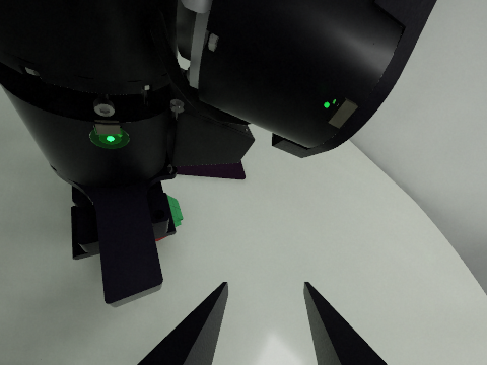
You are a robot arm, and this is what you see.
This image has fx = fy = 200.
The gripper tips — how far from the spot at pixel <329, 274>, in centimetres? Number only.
26.5
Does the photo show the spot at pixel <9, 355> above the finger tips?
no
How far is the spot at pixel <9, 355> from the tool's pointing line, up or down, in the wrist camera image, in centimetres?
6.9 down
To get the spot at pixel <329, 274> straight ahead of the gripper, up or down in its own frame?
down
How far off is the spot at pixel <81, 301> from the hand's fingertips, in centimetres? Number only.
18.6
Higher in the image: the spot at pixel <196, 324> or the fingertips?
the fingertips
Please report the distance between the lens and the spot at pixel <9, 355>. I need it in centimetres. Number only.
14.8
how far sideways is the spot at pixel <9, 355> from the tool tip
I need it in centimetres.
19.2 left
